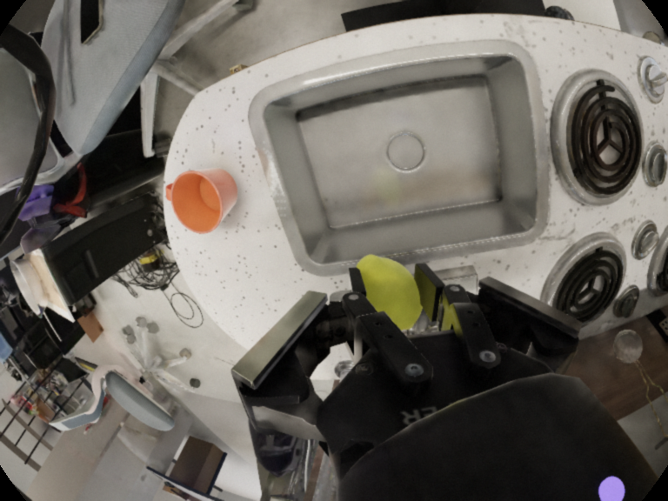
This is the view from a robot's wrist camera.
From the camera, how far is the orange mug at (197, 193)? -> ~9.6 in
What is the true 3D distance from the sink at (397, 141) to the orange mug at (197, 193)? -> ~8.3 in
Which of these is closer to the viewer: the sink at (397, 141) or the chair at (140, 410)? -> the sink
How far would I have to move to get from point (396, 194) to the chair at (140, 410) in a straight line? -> ~65.8 in
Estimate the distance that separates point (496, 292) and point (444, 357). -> ~2.0 in
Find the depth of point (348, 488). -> ~1.6 in
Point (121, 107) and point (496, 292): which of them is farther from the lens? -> point (121, 107)
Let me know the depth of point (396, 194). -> ~11.5 in
